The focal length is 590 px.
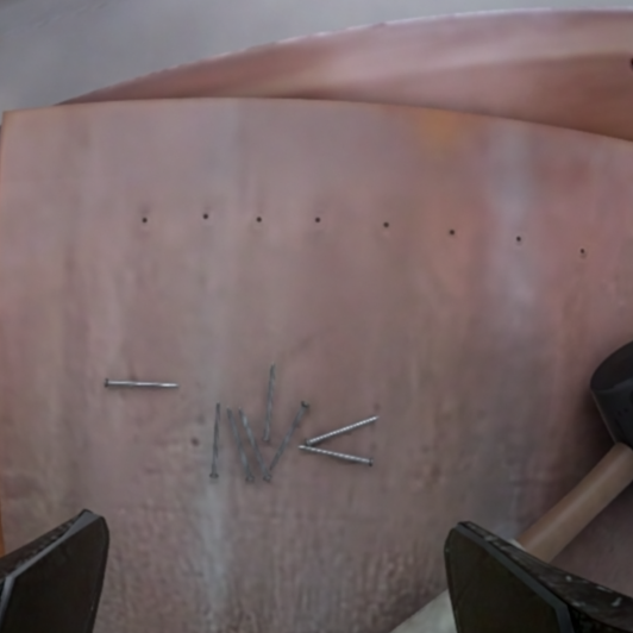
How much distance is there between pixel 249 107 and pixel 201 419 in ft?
0.515

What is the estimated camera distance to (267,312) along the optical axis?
0.284 metres

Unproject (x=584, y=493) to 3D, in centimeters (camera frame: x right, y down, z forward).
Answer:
(13.1, 8.2, 25.7)

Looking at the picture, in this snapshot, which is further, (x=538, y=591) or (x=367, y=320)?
(x=367, y=320)

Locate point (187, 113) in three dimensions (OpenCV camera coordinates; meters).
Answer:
(-0.063, -0.103, 0.281)

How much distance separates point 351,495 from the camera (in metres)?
0.287

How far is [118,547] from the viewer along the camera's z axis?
28.0cm

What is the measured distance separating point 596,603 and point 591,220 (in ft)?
0.840

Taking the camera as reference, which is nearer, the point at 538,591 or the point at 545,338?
the point at 538,591

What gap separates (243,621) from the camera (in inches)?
11.19

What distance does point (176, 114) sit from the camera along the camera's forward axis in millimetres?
281

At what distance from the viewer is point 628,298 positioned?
29.5cm

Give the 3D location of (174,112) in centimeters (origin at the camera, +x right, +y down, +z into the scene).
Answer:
(-7.0, -10.4, 28.1)

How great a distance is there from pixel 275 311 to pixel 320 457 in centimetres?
7.5

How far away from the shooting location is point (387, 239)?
0.942ft

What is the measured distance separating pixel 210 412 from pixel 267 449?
0.110 feet

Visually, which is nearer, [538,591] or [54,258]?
[538,591]

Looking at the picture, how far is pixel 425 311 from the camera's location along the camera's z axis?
28.8 cm

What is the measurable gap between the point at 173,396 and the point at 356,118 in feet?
0.544

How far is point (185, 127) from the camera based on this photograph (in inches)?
11.08

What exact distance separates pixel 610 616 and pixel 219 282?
237 millimetres
